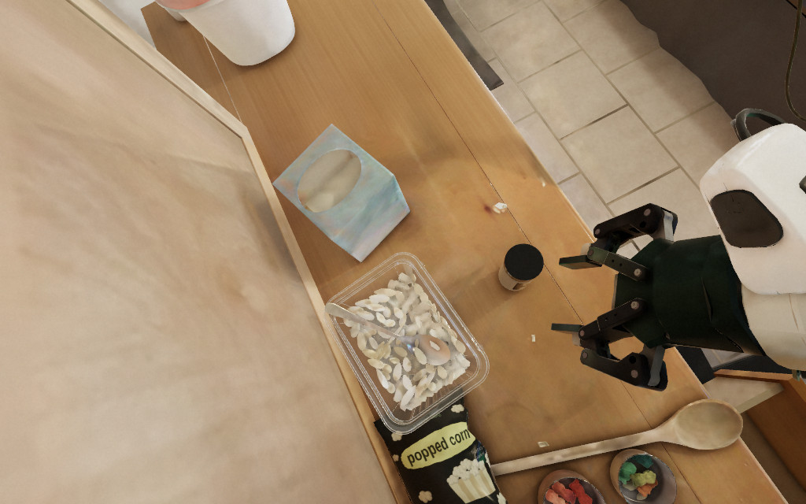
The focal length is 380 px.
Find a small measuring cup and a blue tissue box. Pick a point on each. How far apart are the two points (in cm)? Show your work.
Small measuring cup: at (663, 478), depth ≈ 44.7 cm
Blue tissue box: at (357, 219), depth ≈ 46.2 cm
Offset across the image ≈ 47.0 cm
Depth offset = 46.2 − 44.7 = 1.5 cm
Straight-line distance = √(offset across the image² + depth offset²) = √(47.0² + 1.5²) = 47.0 cm
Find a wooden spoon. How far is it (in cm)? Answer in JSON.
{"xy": [700, 431], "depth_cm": 45.0}
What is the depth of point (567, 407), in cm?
48.4
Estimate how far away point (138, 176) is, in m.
0.319
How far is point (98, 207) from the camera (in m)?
0.261
